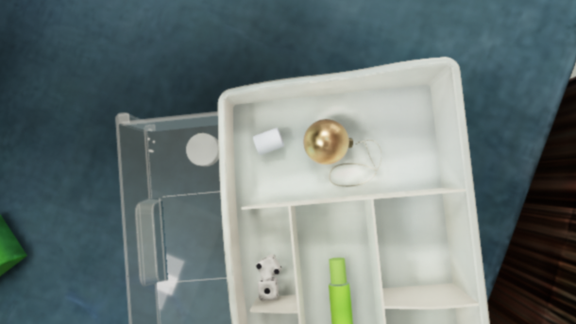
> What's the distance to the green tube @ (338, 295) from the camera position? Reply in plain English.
The camera is 11.5 inches from the green tube @ (338, 295).
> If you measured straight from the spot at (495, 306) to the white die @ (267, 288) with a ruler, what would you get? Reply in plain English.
Around 30.9 inches.
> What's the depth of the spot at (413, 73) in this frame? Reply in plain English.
Roughly 10.6 inches.
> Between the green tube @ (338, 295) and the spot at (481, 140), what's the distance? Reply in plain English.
approx 11.6 inches
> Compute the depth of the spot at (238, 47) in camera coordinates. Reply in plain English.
About 20.3 inches.
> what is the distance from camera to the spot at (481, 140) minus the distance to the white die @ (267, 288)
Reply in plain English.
The gap is 7.5 inches.
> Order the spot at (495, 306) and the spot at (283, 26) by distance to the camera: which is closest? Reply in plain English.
That's the spot at (283, 26).
